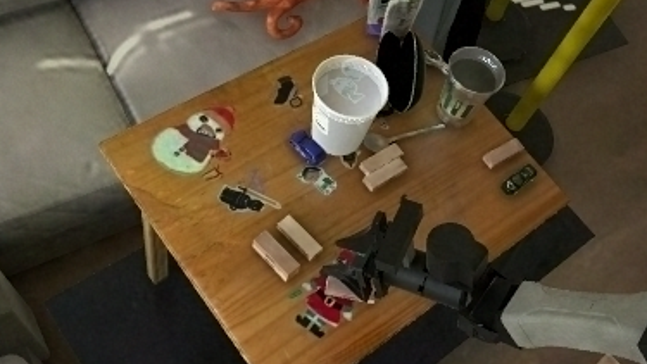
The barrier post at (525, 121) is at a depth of 2.23 metres.
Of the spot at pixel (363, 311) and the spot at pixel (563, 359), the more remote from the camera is the spot at pixel (563, 359).
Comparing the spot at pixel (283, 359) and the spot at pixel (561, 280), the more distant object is the spot at pixel (561, 280).
